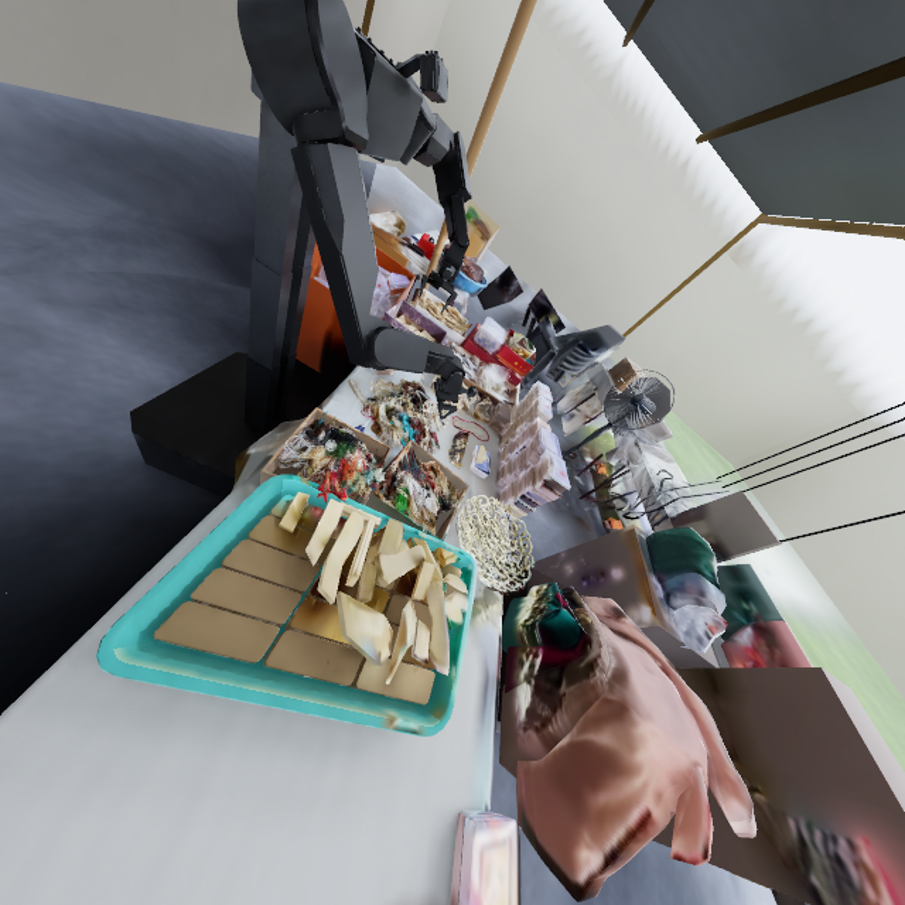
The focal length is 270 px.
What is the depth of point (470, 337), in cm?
130.3
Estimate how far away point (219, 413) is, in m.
1.084
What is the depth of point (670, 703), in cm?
64.1
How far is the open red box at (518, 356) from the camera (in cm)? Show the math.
True size ≈ 19.2 cm
Edges: (504, 342), (531, 369)
Apparent size = sqrt((531 - 504)^2 + (369 - 342)^2) = 38 px
Depth = focal length * true size / apparent size = 270 * 19.2 / 38 = 136.4 cm
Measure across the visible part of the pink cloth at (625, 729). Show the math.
True size ≈ 50.6 cm
Edges: (516, 782), (696, 696)
Apparent size = sqrt((696 - 516)^2 + (782 - 696)^2) = 199 px
